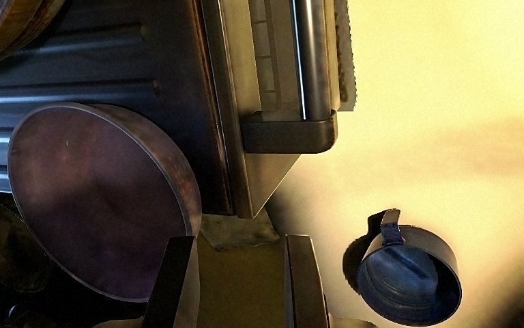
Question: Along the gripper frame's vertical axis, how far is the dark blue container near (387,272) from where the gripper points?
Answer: Down 10.7 in

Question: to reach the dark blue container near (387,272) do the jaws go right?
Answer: Yes

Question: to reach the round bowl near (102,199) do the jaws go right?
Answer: No

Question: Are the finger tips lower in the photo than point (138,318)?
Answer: No

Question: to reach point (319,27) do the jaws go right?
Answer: Yes

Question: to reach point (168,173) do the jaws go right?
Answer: No

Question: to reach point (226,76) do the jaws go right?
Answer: No

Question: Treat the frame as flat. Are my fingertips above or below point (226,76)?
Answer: Below

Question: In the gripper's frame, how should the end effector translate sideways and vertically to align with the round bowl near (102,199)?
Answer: Left 3.8 in, down 2.5 in

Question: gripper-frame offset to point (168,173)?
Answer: Left 1.5 in, down 0.5 in, forward 3.2 in

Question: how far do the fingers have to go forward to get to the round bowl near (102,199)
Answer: 5.6 in

